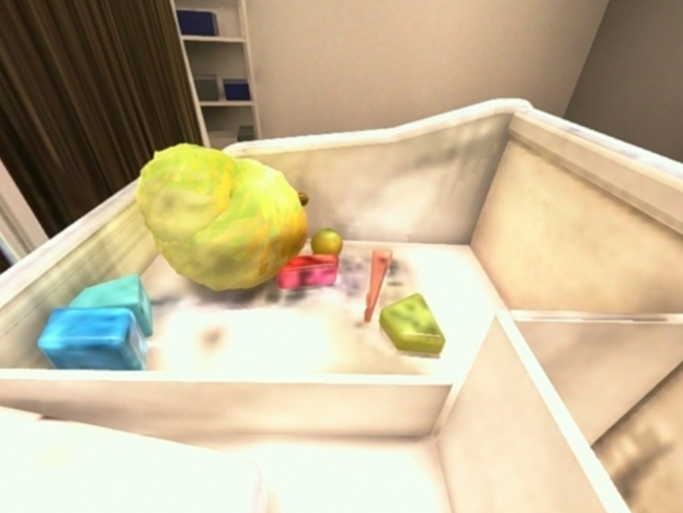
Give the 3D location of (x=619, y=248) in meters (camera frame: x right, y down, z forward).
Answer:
(0.064, -0.002, 0.070)

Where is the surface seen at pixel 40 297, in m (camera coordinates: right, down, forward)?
(-0.073, 0.010, 0.080)

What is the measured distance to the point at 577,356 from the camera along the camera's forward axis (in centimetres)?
5.3

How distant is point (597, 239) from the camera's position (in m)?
0.076

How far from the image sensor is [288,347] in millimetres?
95

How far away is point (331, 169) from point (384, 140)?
0.023 meters

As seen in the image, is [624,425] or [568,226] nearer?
[624,425]

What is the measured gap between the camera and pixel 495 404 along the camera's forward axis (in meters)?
0.047

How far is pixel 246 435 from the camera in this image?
7.3 centimetres

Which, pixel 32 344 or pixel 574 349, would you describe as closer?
pixel 574 349

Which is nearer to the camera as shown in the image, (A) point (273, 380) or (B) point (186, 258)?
(A) point (273, 380)

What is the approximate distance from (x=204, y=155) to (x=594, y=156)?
0.103m

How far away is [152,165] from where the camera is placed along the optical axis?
0.294ft

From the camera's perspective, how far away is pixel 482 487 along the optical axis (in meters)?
0.050

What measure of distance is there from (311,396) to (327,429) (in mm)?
14

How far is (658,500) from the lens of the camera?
0.058m

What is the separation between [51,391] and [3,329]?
2.2 centimetres
